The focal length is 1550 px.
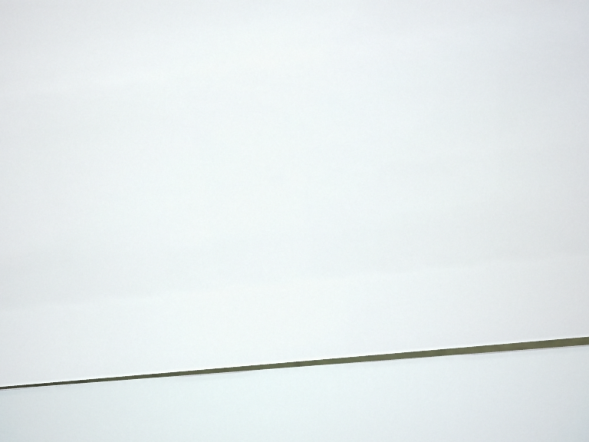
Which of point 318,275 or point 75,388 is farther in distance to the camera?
point 75,388

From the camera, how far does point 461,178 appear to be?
0.408 metres

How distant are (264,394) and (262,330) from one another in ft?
0.630

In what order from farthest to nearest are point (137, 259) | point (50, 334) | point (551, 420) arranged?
point (551, 420) > point (50, 334) > point (137, 259)

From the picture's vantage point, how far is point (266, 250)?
0.441 meters

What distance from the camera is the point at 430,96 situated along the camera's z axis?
0.377m

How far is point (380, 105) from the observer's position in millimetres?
381

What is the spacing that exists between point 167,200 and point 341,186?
1.87 inches

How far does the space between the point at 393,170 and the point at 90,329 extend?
0.137 m

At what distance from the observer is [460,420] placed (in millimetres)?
647

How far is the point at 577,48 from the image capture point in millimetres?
361

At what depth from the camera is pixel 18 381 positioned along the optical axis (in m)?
0.553

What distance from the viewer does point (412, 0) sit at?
35.3 cm

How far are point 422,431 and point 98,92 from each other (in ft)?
1.012

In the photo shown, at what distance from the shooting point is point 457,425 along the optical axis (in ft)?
2.112

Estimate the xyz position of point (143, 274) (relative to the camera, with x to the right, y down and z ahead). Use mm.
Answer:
(-44, 16, 454)

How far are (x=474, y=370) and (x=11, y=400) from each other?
21.6 cm

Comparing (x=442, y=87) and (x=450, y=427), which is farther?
(x=450, y=427)

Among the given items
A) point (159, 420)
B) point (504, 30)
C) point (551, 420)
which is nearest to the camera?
point (504, 30)

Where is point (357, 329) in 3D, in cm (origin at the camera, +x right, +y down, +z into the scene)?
(2.1, 3.5, 50.3)

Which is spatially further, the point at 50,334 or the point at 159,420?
the point at 159,420

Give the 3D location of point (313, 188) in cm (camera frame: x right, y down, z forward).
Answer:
(0.5, -0.9, 41.3)
